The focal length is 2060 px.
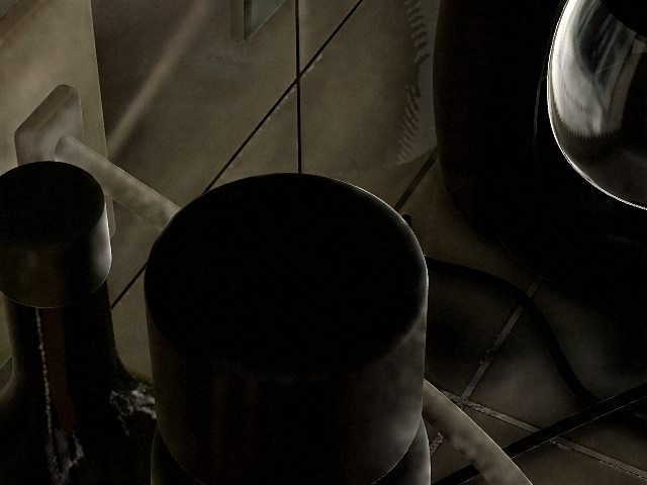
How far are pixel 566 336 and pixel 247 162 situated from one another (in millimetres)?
199

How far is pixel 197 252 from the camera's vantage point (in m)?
0.475

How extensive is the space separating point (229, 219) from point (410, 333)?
0.052m

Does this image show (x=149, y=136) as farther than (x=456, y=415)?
Yes

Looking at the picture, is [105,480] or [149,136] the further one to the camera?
[149,136]

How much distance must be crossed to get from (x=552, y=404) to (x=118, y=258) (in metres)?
0.250

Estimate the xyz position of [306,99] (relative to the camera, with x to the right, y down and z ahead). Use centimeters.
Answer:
(-0.7, -5.6, 80.6)

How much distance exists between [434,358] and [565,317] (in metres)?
0.063

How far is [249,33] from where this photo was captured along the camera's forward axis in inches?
28.32

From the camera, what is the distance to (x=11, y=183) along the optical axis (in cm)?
53.2

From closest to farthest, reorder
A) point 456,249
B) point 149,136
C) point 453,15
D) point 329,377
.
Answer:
point 329,377 < point 149,136 < point 453,15 < point 456,249

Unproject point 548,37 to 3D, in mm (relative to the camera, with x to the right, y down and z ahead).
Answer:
(91, -83, 831)

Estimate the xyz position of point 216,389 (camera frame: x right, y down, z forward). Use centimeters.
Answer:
(-2.4, 3.3, 46.0)

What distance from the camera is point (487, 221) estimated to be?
0.931 m

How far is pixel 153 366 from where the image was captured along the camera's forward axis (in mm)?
484

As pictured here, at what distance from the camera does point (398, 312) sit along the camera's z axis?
463 mm

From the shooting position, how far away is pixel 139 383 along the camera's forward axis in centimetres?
58.9

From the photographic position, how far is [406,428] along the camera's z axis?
19.32 inches

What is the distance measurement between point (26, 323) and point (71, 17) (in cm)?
10.1

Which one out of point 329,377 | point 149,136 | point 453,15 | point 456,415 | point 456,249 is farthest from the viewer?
point 456,249

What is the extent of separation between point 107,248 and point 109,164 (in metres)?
0.063

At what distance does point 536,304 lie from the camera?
914 mm

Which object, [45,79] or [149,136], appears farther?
[149,136]
